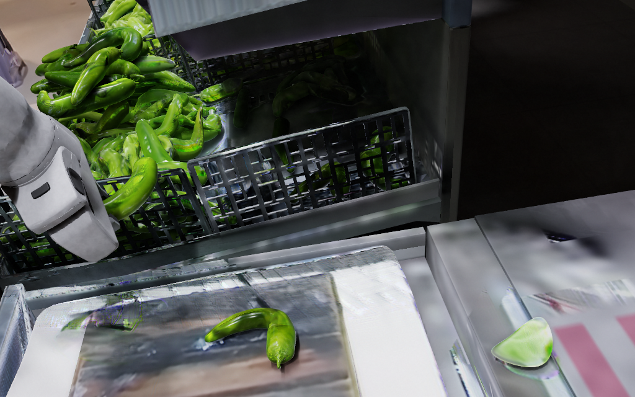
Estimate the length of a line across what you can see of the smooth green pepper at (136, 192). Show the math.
Real span ≈ 3.4 cm
Edges: (125, 183), (146, 200)
Apparent span = √((146 - 125)² + (200 - 183)²) = 27 px
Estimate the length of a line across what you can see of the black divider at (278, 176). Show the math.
Real span ≈ 35.7 cm
Edges: (198, 196), (412, 143)
Apparent span = √((412 - 198)² + (196 - 143)²) = 220 px
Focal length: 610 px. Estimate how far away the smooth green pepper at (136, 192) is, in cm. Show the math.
Distance from the camera = focal length · real span / apparent span = 610 · 3.4 / 27 = 76.8 cm
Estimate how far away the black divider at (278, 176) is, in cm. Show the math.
Distance from the camera = focal length · real span / apparent span = 610 · 35.7 / 220 = 99.0 cm
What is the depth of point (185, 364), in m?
0.866
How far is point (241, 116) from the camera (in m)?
1.330
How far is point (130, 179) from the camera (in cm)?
81.5
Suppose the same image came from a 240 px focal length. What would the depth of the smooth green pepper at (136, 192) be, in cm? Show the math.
Distance from the camera = focal length · real span / apparent span = 240 · 3.4 / 27 = 30.2 cm
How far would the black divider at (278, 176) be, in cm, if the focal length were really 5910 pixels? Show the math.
Distance from the camera = focal length · real span / apparent span = 5910 · 35.7 / 220 = 959.0 cm
